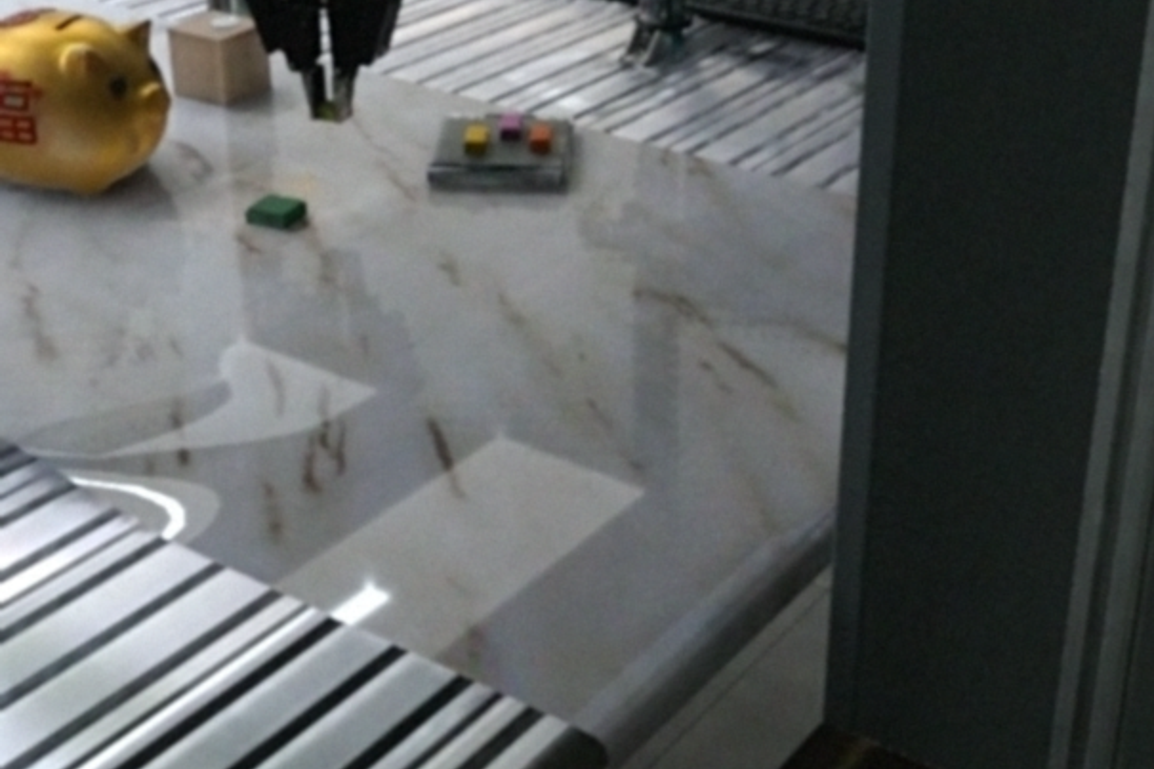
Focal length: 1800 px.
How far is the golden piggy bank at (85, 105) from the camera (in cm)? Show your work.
Physical span ≈ 13.3 cm
Opposite edges: (85, 13), (85, 194)
Span in pixels = 194 − 13 = 181 px
Distance = focal length × physical span / span in pixels = 1800 × 13.3 / 181 = 132.3 cm
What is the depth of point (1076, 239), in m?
1.08
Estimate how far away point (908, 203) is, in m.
0.85
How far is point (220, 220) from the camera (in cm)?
128.2
